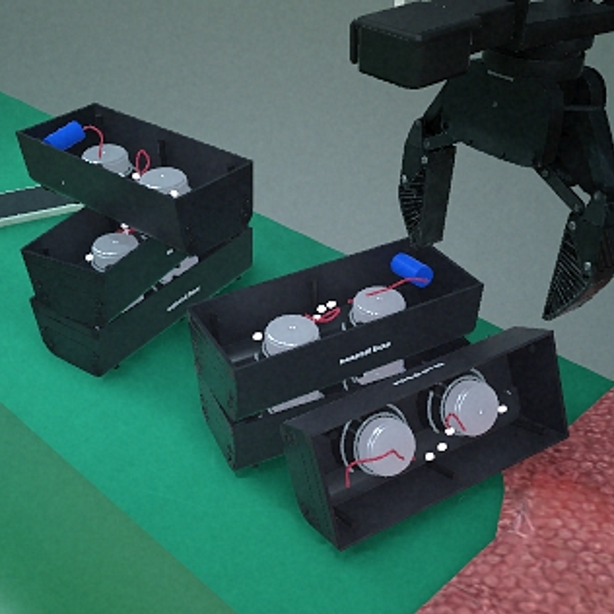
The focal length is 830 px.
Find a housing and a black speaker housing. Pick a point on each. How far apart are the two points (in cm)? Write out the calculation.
Housing: pixel (331, 323), depth ≈ 69.4 cm
Black speaker housing: pixel (492, 395), depth ≈ 65.0 cm
Difference in the image plane ≈ 13.7 cm
Depth difference = 69.4 - 65.0 = 4.4 cm
Distance = √(difference in the image plane² + depth difference²) = √(13.7² + 4.4²) = 14.4 cm
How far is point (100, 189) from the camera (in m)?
0.728
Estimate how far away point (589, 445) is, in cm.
66.9
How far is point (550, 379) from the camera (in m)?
0.662
